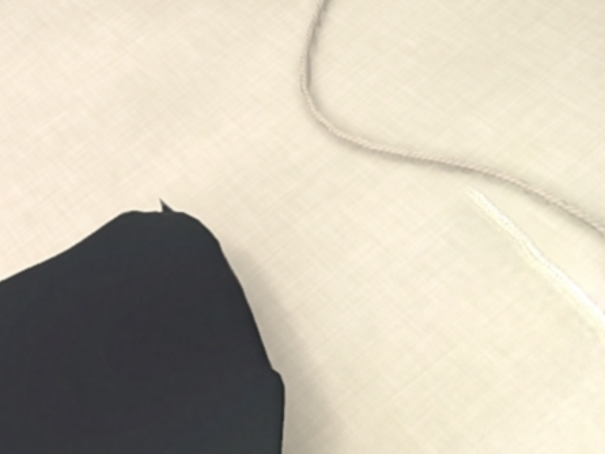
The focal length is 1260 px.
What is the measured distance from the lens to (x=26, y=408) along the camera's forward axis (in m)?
0.779

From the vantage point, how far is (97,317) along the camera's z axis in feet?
2.638

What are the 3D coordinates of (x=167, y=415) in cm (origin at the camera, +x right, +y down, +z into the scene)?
(-7.6, 10.7, 72.0)

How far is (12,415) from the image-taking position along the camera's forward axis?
2.562ft

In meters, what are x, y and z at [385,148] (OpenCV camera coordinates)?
(0.057, -0.054, 0.876)

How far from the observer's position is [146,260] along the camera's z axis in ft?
2.685

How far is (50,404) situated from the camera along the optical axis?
0.772m

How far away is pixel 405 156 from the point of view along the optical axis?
864 millimetres

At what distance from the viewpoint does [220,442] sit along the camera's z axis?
68.8cm

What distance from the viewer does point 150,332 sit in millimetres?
775
